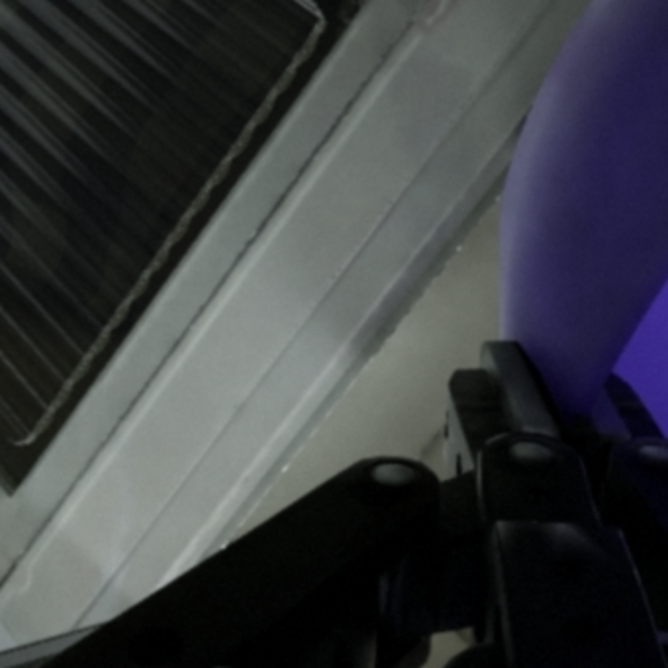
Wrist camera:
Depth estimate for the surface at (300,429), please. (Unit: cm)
28.4 centimetres.

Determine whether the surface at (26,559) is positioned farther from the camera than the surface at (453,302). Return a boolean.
False

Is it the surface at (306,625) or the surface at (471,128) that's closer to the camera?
The surface at (306,625).

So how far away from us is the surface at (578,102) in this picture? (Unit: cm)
15.5 centimetres.

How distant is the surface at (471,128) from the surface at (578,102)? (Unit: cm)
10.4 centimetres.

